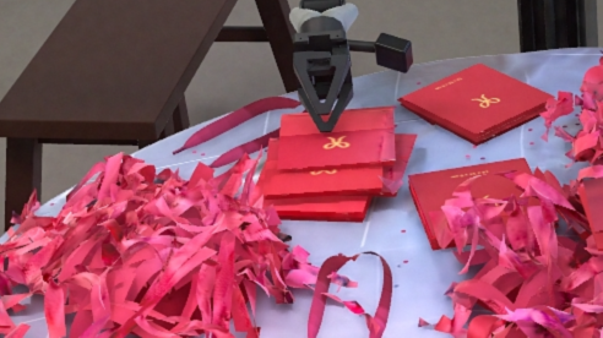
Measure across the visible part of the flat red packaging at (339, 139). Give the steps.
True size: about 13.8 cm
Edges: (279, 144), (394, 135)
Size in pixels = sqrt((394 - 279)^2 + (144 - 135)^2) = 115 px
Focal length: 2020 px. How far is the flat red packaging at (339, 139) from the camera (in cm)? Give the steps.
Distance = focal length * true size / size in pixels = 2020 * 13.8 / 115 = 242.4 cm
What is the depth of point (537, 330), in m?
1.869
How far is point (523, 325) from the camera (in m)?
1.879
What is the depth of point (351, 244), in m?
2.280
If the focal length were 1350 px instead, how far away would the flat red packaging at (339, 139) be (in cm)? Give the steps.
Distance = focal length * true size / size in pixels = 1350 * 13.8 / 115 = 162.0 cm
